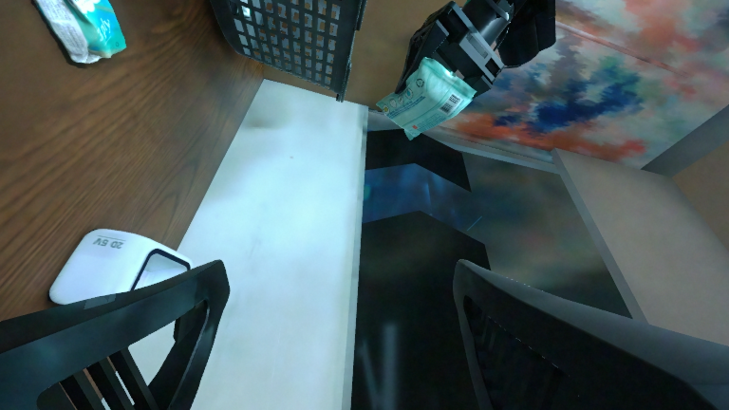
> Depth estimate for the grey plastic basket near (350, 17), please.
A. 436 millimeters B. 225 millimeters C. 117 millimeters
A
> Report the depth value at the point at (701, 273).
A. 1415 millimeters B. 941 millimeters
B
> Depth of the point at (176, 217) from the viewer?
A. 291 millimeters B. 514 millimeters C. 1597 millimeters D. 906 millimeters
B
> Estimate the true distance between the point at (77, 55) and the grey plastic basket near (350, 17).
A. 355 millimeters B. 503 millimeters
A
